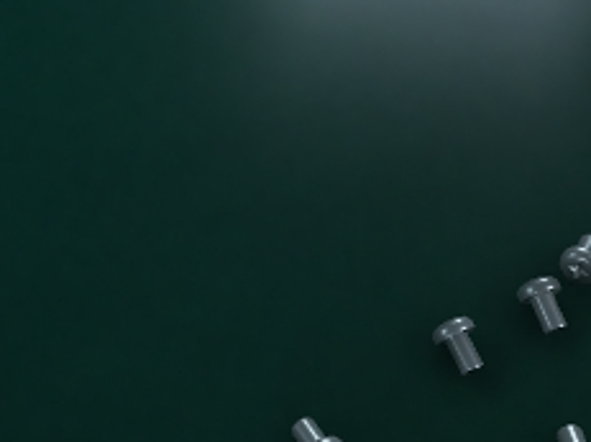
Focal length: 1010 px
**Question:** From this vantage point, how far off is the surface at (249, 392)? Roughly is fine.
**Answer:** About 13cm from the camera.

**Question:** checking depth order, the surface at (211, 154) or the surface at (477, 402) nearer the camera?
**Answer:** The surface at (477, 402) is the nearer one.

**Question:** Find the distance between the surface at (461, 279) and the camera. Roughly is fine.
**Answer:** Around 14cm.

